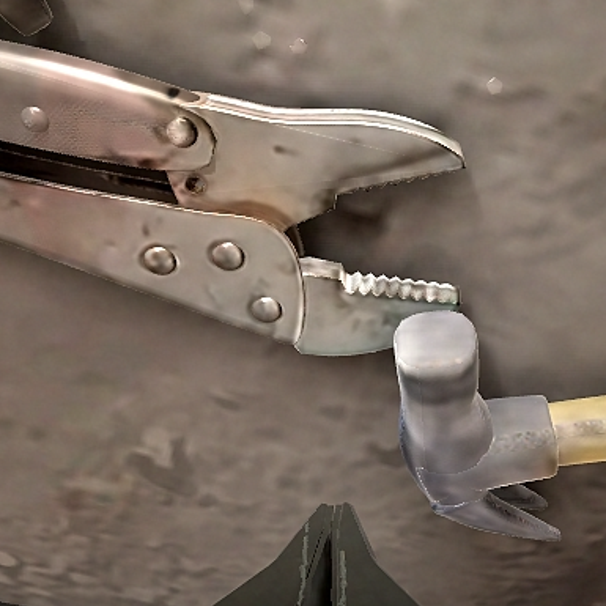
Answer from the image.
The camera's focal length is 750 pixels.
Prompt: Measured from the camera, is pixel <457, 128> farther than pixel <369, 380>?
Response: no

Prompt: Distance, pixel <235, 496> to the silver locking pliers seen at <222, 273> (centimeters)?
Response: 11.3

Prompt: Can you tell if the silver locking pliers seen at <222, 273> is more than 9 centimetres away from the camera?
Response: yes

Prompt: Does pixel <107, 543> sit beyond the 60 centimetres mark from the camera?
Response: no

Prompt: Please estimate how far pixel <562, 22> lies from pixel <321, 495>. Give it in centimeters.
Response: 17.5

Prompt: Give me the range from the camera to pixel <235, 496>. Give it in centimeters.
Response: 27.2

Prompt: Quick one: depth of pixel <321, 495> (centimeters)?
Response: 26.8

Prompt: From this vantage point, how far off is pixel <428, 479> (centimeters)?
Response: 21.2

